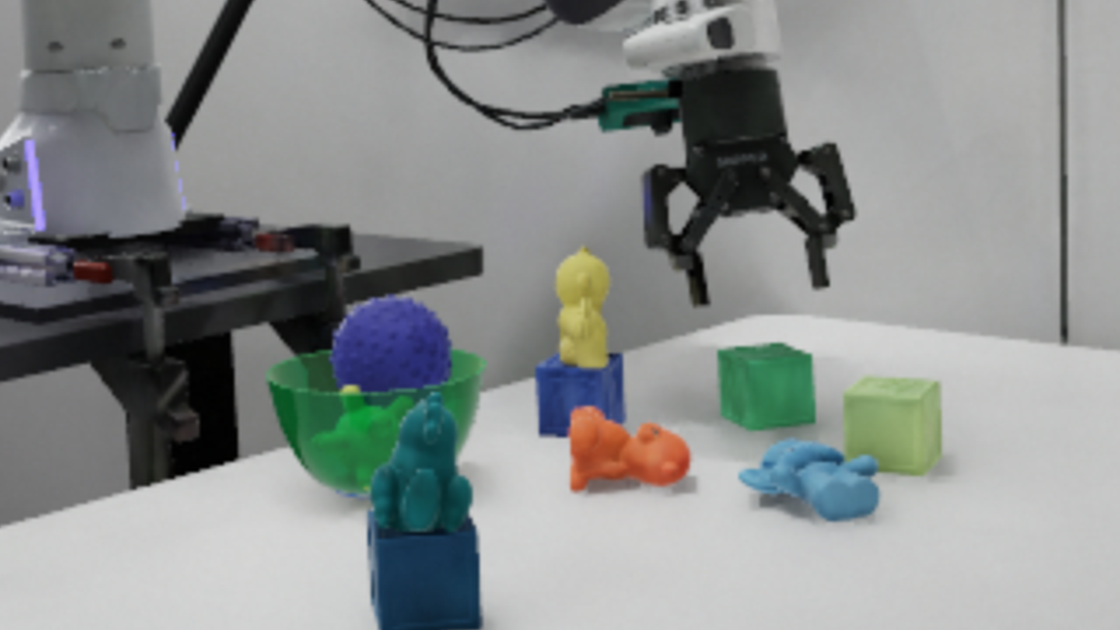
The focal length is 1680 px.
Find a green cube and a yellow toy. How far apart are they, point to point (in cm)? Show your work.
Green cube: pixel (778, 386), depth ≈ 126.2 cm
Yellow toy: pixel (582, 309), depth ≈ 127.2 cm
Offset across the image ≈ 15.7 cm
Depth offset = 127.2 - 126.2 = 1.0 cm
Straight-line distance = √(offset across the image² + depth offset²) = √(15.7² + 1.0²) = 15.7 cm
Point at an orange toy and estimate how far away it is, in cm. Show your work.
Location: (607, 460)
Edges: (571, 449), (689, 449)
Size in pixels = 689 - 571 = 118 px
Real size ≈ 7.9 cm
Distance from the camera = focal length × real size / size in pixels = 1680 × 7.9 / 118 = 112.5 cm
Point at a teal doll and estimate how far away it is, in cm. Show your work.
Location: (425, 505)
Edges: (421, 402), (421, 532)
Size in pixels = 532 - 402 = 130 px
Real size ≈ 6.8 cm
Distance from the camera = focal length × real size / size in pixels = 1680 × 6.8 / 130 = 87.9 cm
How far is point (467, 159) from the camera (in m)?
2.023
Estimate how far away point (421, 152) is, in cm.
207.8
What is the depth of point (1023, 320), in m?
1.541
